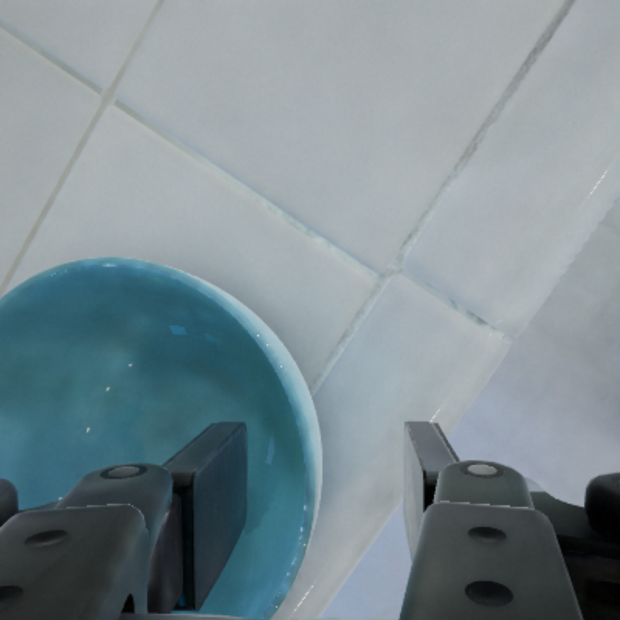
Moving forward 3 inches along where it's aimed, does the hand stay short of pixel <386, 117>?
No.

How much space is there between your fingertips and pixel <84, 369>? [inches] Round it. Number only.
4

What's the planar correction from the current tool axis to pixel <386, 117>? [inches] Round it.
right by 1; up by 4

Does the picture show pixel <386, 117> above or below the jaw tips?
Above.

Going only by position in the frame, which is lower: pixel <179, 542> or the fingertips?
Pixel <179, 542>.

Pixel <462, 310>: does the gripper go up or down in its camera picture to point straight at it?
up

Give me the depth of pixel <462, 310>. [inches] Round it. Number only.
6

